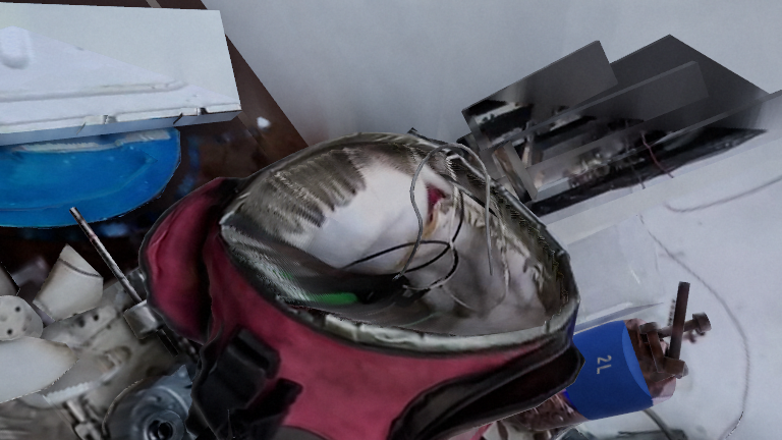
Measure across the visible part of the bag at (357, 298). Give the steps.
True span ≈ 28.2 cm
Edges: (200, 348), (558, 236)
Span in pixels = √((558 - 200)² + (348 - 236)²) = 375 px
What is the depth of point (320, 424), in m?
0.447
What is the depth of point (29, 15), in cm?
54.2
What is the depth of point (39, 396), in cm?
44.8
